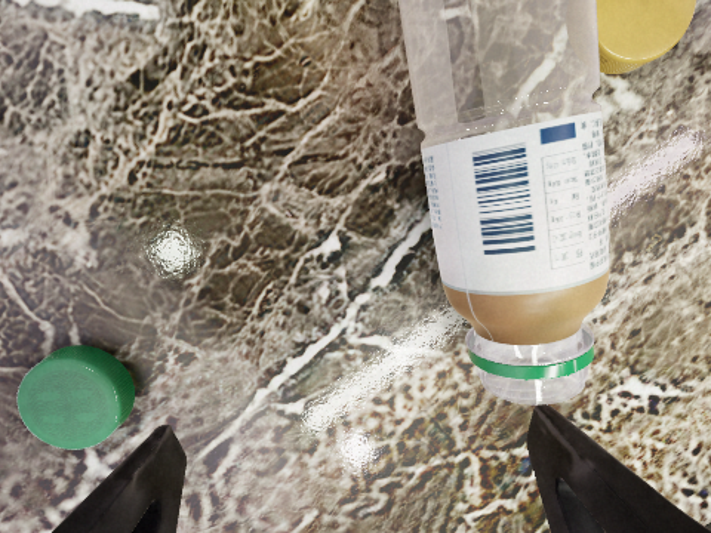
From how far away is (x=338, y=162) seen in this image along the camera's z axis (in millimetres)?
158

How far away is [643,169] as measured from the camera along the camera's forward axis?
6.66 inches

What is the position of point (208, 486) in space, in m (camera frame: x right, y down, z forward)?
(-0.065, 0.097, 0.180)

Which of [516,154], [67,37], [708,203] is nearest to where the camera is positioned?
[516,154]

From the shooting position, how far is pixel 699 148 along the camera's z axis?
0.169 meters

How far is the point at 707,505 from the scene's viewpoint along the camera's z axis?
0.674 feet

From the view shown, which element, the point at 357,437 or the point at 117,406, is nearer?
the point at 117,406

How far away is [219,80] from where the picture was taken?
0.148 meters

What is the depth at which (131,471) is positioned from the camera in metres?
0.079

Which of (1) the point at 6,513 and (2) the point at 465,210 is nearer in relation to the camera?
(2) the point at 465,210

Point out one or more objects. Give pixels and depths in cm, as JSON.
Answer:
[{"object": "coffee bottle", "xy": [498, 191], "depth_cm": 11.6}, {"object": "green bottle cap", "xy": [89, 388], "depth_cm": 15.5}]

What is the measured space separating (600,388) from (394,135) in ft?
0.467

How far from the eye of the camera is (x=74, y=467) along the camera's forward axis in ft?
0.568

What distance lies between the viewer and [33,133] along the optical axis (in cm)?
14.6

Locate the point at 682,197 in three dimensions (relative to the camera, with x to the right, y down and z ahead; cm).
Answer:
(13.1, -2.8, 17.3)

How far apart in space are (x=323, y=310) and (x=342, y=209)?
4.2 centimetres

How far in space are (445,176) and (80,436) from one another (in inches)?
6.58
